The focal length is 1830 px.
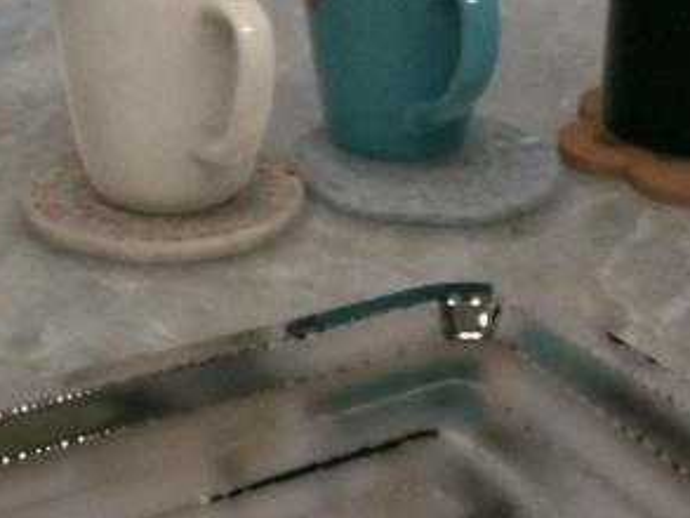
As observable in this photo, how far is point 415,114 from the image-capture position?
70.0 cm

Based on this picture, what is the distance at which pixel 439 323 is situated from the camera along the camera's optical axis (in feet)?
1.972

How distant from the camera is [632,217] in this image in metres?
0.694

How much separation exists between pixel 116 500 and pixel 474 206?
0.220 meters

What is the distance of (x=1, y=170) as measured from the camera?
727mm

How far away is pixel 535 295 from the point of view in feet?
1.987

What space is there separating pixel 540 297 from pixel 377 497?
11.8 cm

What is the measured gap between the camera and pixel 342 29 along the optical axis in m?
0.690

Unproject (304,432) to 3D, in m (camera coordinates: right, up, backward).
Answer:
(-0.012, -0.051, -0.546)

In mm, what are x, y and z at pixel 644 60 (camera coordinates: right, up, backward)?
(118, 79, -718)

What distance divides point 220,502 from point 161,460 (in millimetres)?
29

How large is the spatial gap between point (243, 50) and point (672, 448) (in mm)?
189

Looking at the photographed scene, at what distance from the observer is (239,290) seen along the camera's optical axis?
635mm

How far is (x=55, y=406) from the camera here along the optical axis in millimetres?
540
